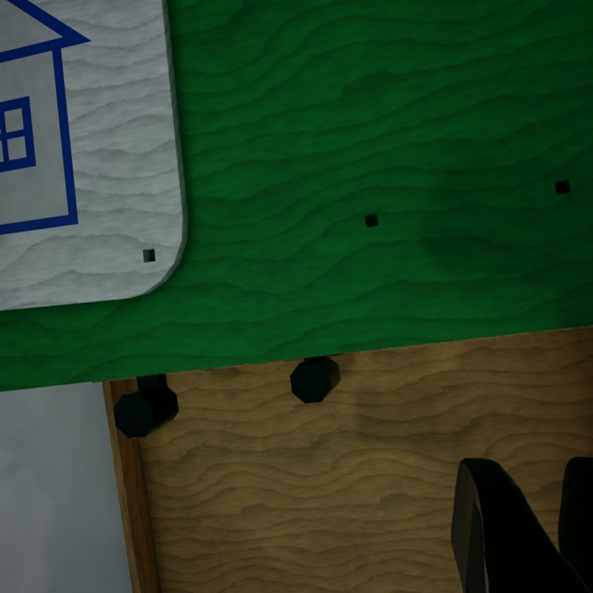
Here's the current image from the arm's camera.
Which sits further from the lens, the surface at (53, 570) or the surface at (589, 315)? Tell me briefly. Looks like the surface at (53, 570).
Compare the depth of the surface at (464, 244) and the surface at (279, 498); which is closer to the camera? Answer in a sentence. The surface at (464, 244) is in front.
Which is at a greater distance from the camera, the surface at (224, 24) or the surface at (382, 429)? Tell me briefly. The surface at (382, 429), I'd say.
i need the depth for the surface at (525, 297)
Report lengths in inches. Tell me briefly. About 5.3 in from the camera.
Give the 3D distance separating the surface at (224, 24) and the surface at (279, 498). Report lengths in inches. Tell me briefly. Looks like 7.6 in.
